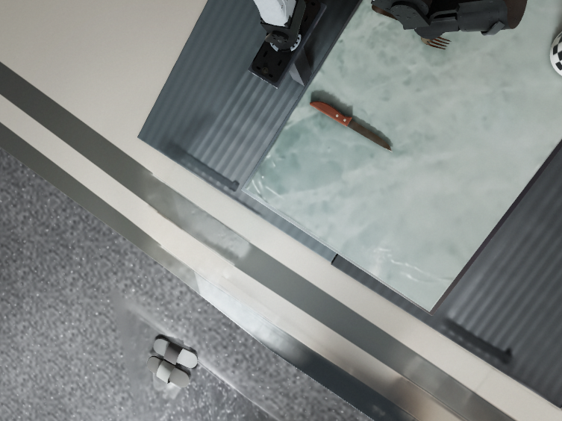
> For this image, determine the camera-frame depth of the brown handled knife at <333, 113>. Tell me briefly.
737 millimetres from the camera.
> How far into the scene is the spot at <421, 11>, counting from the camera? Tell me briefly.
Around 398 millimetres.
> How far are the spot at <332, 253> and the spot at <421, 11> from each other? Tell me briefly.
799 millimetres
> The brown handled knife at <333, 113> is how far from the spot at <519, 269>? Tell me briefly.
Estimated: 766 millimetres.
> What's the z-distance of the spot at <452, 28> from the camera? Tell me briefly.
424 millimetres or so.
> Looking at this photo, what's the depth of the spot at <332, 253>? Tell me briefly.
Depth: 1098 millimetres.
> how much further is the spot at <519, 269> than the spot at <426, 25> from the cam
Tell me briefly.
by 587 millimetres
